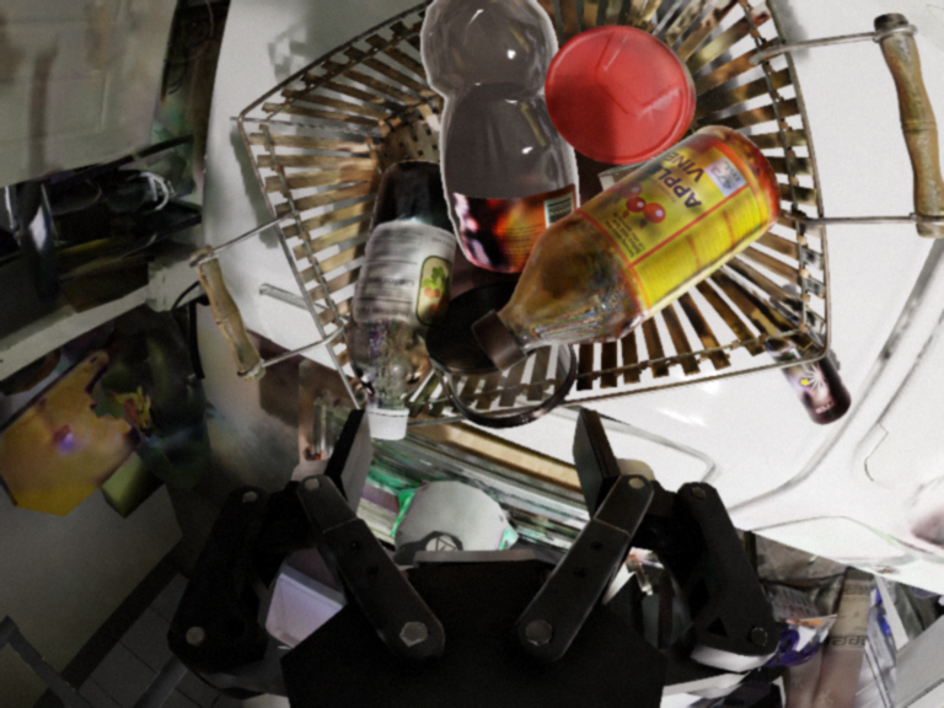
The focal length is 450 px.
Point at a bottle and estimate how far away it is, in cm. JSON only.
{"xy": [381, 357], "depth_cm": 27.6}
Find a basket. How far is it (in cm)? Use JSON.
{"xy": [913, 125], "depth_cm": 11.0}
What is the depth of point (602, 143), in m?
0.17
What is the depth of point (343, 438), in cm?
14.3
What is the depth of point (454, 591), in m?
0.09
